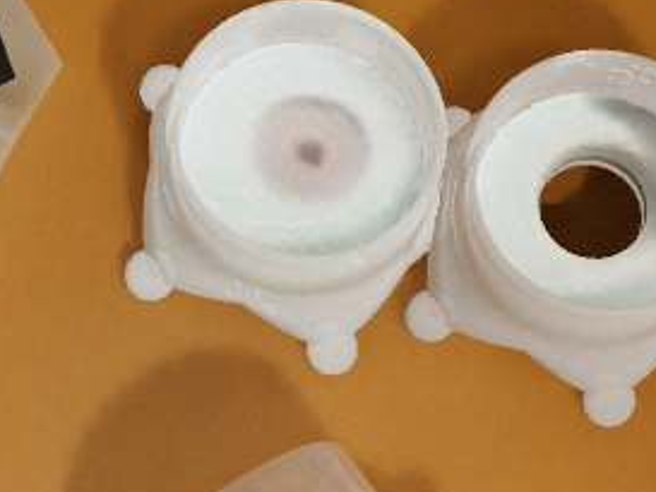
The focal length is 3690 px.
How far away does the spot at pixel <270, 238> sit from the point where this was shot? 511 mm.
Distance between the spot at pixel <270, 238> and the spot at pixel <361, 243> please 13 mm.
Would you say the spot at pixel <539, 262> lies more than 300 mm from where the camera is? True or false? True.
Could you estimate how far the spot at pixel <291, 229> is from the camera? 512 mm.
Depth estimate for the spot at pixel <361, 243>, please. 512 mm.
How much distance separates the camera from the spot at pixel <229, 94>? 517 mm.
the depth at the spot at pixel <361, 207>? 514 mm.
